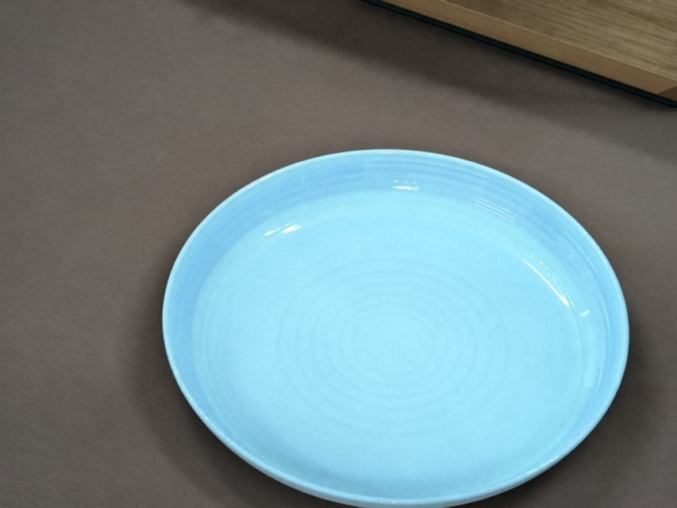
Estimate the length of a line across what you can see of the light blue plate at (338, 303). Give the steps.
Physical size ≈ 18.7 cm
Edge pixels: (162, 328), (629, 328)
Size in pixels = 629 − 162 = 467 px
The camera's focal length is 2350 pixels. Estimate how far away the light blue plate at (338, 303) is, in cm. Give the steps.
Distance = focal length × physical size ÷ size in pixels = 2350 × 18.7 ÷ 467 = 94.1 cm
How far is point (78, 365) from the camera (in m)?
0.94
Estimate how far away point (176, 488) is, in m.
0.90
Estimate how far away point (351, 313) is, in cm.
95.9
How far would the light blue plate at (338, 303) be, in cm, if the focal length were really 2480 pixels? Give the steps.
Distance = focal length × physical size ÷ size in pixels = 2480 × 18.7 ÷ 467 = 99.3 cm
